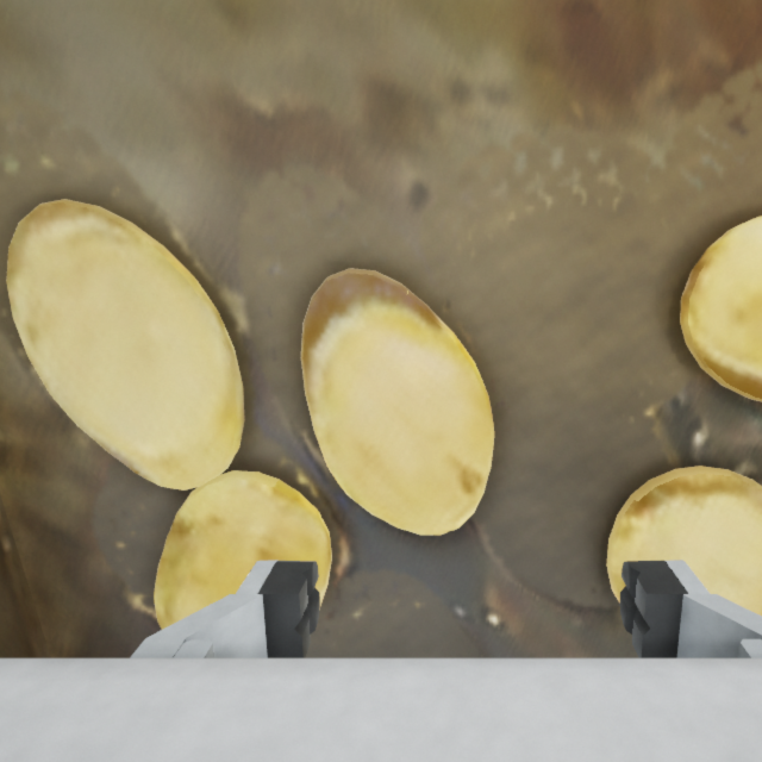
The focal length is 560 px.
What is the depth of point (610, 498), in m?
0.23
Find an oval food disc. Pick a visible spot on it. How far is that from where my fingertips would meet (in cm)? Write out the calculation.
Where the fingertips would meet: at (469, 582), depth ≈ 14.6 cm
Oval food disc: at (383, 436), depth ≈ 21.1 cm
Forward = object depth - fingertip depth = 21.1 - 14.6 = 6.5 cm
Right of the fingertips ≈ -3.0 cm
Down from the fingertips ≈ -3.2 cm
Straight-line distance = sqrt(forward^2 + right^2 + down^2) = sqrt(6.5^2 + (-3.0)^2 + (-3.2)^2) = 7.8 cm
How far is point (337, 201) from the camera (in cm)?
20.3
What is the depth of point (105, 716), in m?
0.08
